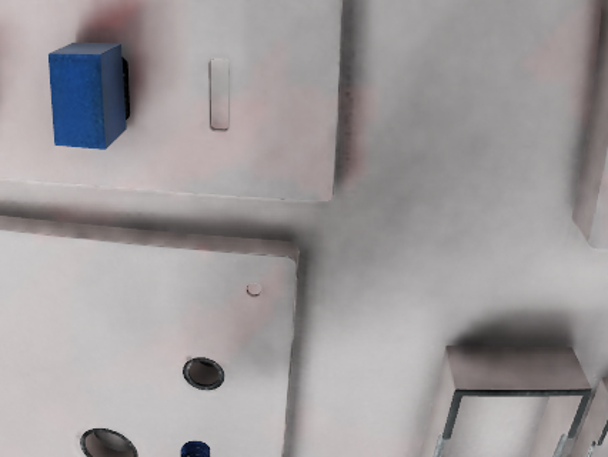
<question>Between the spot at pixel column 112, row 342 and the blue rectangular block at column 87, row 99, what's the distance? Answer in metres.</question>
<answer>0.076 metres</answer>
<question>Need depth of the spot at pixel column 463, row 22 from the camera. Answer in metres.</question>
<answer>0.141 metres</answer>
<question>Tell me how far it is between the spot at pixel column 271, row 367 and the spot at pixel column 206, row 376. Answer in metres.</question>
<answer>0.022 metres</answer>
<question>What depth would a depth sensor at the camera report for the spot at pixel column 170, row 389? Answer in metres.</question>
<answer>0.180 metres</answer>
